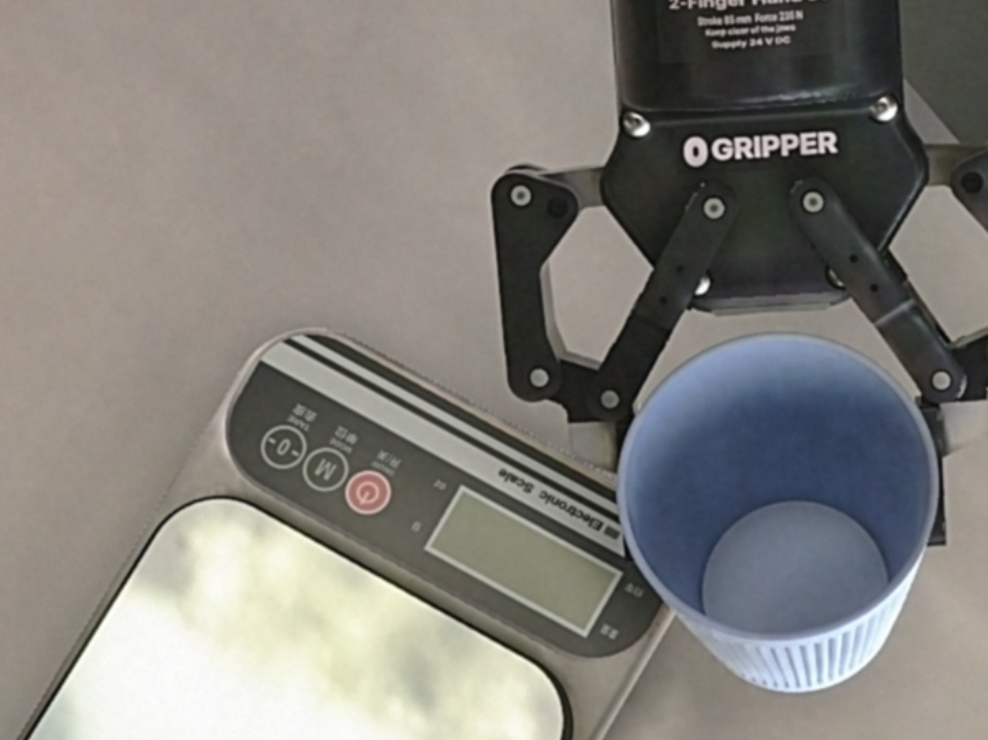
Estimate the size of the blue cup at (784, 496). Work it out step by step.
True span ≈ 8.6 cm
Edges: (665, 378), (899, 611)
Span in pixels = √((899 − 665)² + (611 − 378)²) = 330 px
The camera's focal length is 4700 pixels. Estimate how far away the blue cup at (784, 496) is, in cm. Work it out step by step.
Distance = focal length × true span ÷ span in pixels = 4700 × 8.6 ÷ 330 = 122.5 cm
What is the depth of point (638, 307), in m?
1.212
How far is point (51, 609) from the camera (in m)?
1.387
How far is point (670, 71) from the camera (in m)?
1.184
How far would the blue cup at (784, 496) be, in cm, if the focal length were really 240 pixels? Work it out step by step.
Distance = focal length × true span ÷ span in pixels = 240 × 8.6 ÷ 330 = 6.3 cm
